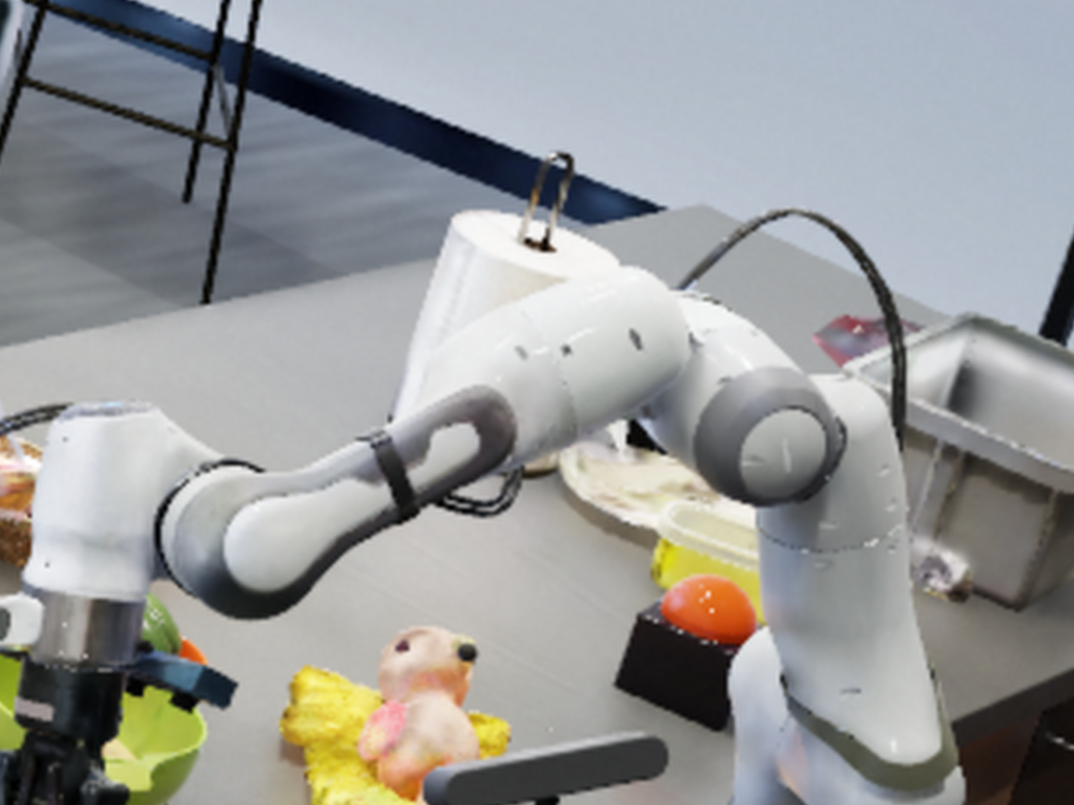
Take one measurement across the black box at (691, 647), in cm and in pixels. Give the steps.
Physical span ≈ 12.7 cm
Edges: (671, 709), (716, 574)
Apparent span = √((716 - 671)² + (709 - 574)²) = 142 px
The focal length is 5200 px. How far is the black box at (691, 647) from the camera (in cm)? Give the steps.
Depth = focal length × physical span / apparent span = 5200 × 12.7 / 142 = 465.1 cm
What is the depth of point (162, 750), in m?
4.096
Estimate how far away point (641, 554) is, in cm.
500.7
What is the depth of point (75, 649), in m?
3.583
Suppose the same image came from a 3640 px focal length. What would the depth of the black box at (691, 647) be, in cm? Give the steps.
Depth = focal length × physical span / apparent span = 3640 × 12.7 / 142 = 325.5 cm
